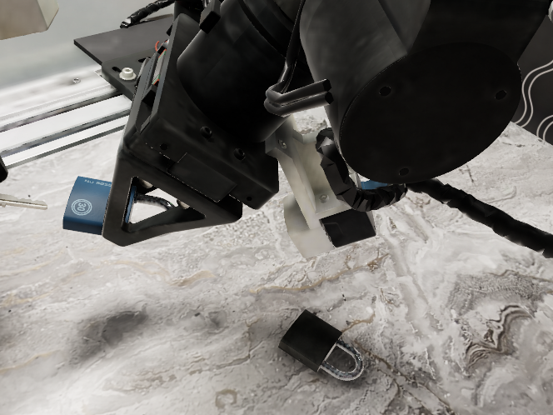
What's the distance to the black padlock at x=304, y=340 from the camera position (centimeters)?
Approximately 35.9 cm
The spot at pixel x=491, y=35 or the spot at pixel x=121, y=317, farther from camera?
The spot at pixel x=121, y=317
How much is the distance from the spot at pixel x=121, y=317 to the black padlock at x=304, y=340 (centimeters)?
Approximately 11.5 cm
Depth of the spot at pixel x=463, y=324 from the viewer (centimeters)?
Approximately 41.3 cm
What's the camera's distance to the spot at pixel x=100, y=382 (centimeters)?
Approximately 32.5 cm
